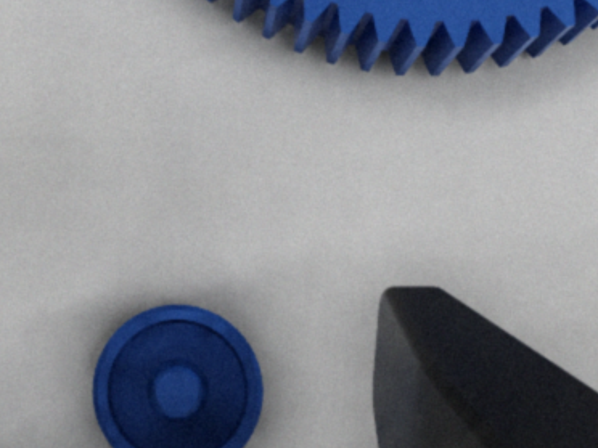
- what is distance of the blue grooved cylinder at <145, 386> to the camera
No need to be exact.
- Approximately 0.09 m
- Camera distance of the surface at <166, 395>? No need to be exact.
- Approximately 0.08 m
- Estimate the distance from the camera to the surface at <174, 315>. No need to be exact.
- Approximately 0.09 m
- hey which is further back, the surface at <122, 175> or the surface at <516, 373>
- The surface at <122, 175>
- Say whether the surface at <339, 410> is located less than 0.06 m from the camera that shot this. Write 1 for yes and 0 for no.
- 0
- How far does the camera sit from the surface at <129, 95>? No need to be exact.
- Approximately 0.11 m
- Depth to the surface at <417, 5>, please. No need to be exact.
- Approximately 0.10 m
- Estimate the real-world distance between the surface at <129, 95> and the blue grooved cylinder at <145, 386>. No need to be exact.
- Approximately 0.03 m
